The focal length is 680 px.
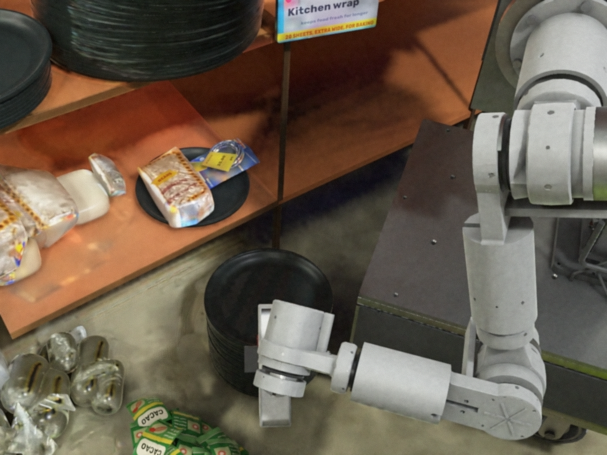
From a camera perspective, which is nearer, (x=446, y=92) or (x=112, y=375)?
(x=112, y=375)

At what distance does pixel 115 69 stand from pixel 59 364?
65.8cm

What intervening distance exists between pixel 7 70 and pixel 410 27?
55.14 inches

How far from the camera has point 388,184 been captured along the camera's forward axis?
1930mm

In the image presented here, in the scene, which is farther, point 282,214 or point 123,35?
point 282,214

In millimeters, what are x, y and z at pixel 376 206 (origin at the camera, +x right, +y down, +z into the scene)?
(201, -58, 1869)

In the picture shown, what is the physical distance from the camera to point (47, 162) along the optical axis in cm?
161.7

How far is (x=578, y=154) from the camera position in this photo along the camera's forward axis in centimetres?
61.1

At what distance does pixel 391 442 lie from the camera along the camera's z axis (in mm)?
1407

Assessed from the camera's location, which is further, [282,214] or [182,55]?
[282,214]

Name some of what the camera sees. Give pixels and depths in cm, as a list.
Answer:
- washing line coil (231, 160): 156.5 cm
- bean bag (20, 184): 137.7 cm

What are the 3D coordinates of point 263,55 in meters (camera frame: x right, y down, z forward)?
(-0.116, -0.500, 1.967)

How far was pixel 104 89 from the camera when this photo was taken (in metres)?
1.08

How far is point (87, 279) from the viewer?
1.39 metres

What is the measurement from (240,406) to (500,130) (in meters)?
0.98

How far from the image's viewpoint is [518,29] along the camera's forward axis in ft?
2.58

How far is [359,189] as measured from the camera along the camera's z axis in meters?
1.91

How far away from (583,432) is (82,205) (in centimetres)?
113.8
